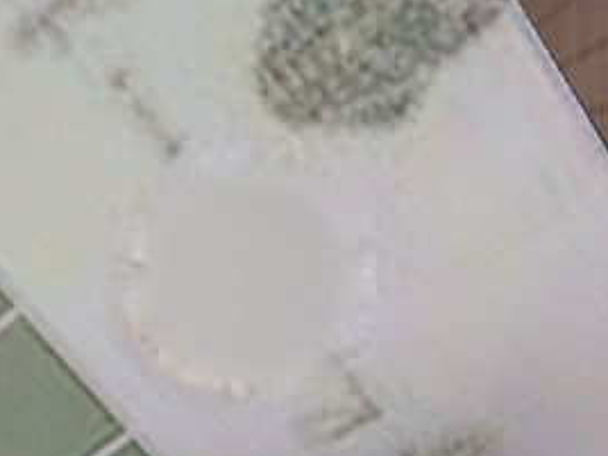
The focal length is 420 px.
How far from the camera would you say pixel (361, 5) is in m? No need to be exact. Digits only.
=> 0.11
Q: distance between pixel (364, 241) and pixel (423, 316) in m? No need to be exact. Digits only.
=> 0.03
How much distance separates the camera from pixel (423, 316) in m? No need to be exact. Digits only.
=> 0.12
